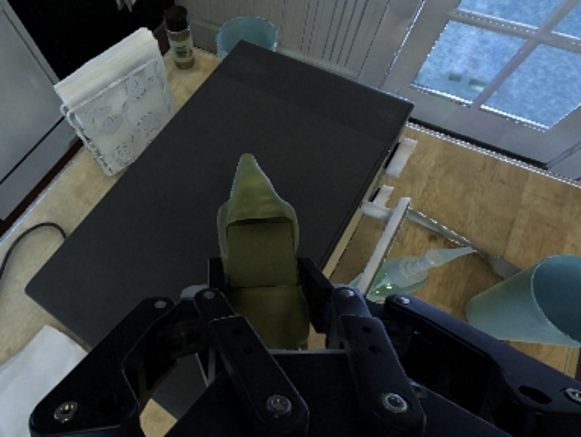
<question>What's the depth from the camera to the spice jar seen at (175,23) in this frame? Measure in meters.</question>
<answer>0.520 m</answer>
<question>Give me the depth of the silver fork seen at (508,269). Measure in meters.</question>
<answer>0.520 m</answer>
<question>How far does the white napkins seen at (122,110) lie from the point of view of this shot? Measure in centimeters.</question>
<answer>41.6 cm</answer>
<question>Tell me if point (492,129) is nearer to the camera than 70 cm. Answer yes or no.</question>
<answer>no</answer>
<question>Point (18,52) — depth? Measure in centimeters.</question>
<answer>100.7 cm</answer>
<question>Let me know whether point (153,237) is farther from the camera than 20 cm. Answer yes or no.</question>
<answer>yes</answer>
